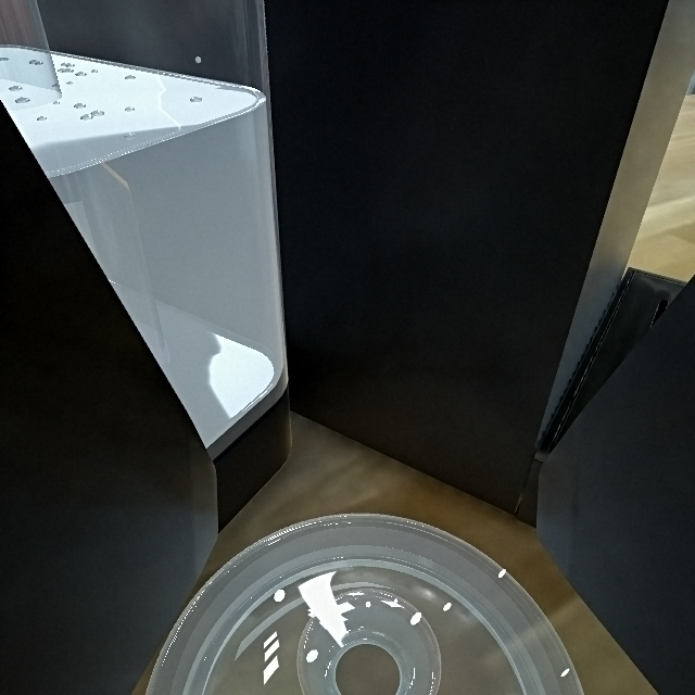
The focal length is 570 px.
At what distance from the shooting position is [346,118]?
0.429ft

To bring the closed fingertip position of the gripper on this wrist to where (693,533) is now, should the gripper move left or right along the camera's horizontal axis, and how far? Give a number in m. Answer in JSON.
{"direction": "right", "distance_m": 0.027}

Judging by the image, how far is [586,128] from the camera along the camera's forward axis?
0.105 m

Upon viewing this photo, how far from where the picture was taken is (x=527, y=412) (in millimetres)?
146

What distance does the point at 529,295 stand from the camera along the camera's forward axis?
0.422 feet

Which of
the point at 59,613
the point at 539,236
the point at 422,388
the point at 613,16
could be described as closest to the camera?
the point at 59,613

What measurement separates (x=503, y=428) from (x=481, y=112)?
8.0cm

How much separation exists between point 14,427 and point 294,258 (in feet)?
0.417

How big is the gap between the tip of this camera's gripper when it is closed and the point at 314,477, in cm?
9.4

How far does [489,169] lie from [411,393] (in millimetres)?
69

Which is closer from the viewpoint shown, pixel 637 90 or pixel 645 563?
pixel 645 563

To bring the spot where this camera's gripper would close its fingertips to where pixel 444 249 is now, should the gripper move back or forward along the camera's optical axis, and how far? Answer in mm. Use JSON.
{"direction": "forward", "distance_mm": 43}

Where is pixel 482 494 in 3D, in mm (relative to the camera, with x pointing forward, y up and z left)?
(170, -44, -40)

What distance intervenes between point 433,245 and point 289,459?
0.294 feet

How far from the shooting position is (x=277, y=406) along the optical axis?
6.53 inches

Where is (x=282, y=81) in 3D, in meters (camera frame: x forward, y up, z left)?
(0.135, 0.063, 0.015)

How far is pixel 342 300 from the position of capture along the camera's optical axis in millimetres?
161

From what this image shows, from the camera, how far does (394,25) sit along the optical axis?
11.4cm

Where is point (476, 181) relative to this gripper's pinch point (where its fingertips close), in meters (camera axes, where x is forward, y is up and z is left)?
(0.030, 0.060, -0.023)

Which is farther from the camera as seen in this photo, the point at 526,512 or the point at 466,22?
the point at 526,512

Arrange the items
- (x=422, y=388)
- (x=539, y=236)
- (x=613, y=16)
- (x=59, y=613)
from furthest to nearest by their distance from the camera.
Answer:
1. (x=422, y=388)
2. (x=539, y=236)
3. (x=613, y=16)
4. (x=59, y=613)

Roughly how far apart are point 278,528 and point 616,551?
117 millimetres

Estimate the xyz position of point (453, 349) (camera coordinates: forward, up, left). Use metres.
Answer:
(0.148, 0.000, -0.027)

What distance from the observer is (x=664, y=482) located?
2.25 inches

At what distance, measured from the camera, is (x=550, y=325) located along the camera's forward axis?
0.425ft

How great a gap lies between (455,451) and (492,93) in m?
0.097
